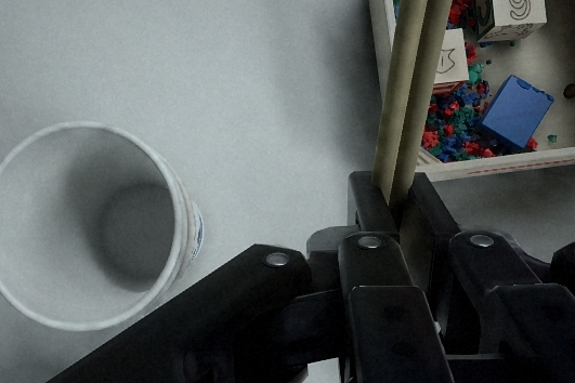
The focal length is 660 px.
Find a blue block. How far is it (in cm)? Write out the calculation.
Location: (514, 107)
Edges: (491, 100), (536, 128)
Span in pixels = sqrt((536 - 491)^2 + (128 - 100)^2) = 53 px
Physical span: about 3.0 cm
Distance from the camera = focal length * physical span / span in pixels = 660 * 3.0 / 53 = 37.4 cm
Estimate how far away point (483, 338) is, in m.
0.110
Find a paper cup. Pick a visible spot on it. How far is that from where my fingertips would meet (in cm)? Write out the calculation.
Where the fingertips would meet: at (383, 207), depth: about 17.2 cm
Paper cup: at (86, 239), depth: about 37.0 cm
Ahead = object depth - fingertip depth = 37.0 - 17.2 = 19.8 cm
Right of the fingertips: about -13.3 cm
Down from the fingertips: about 2.2 cm
Distance = sqrt(ahead^2 + right^2 + down^2) = sqrt(19.8^2 + (-13.3)^2 + 2.2^2) = 24.0 cm
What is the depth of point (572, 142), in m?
0.397
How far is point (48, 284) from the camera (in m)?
0.309
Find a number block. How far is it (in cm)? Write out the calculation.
Location: (500, 7)
Edges: (473, 10), (544, 3)
Span in pixels = sqrt((544 - 473)^2 + (10 - 3)^2) = 71 px
Physical span: about 4.1 cm
Distance from the camera = focal length * physical span / span in pixels = 660 * 4.1 / 71 = 38.1 cm
